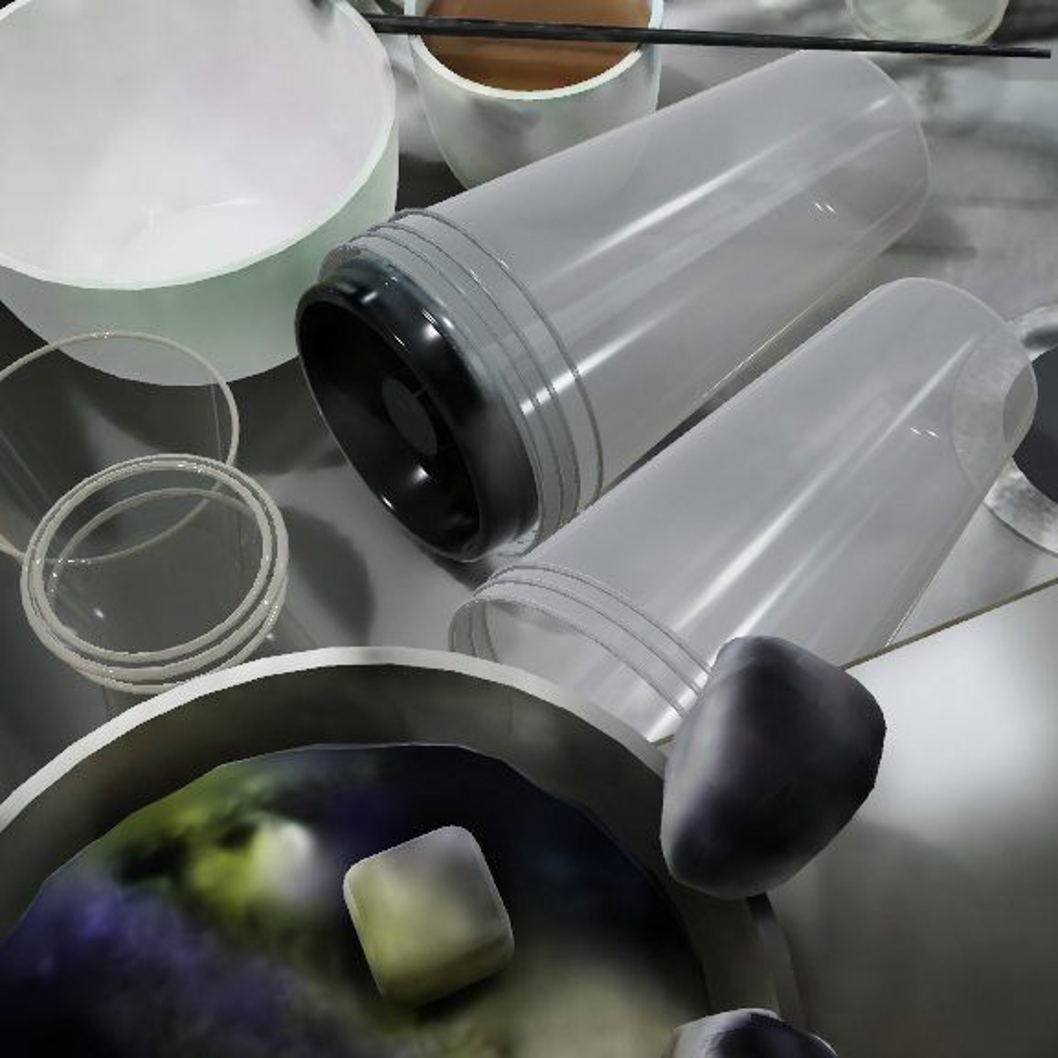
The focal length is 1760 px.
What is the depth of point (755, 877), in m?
0.240
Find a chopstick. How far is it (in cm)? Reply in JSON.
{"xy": [482, 28], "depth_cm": 58.0}
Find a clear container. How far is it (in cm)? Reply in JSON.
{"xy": [597, 309], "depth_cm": 49.6}
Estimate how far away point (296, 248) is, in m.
0.514
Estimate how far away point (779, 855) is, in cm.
23.8
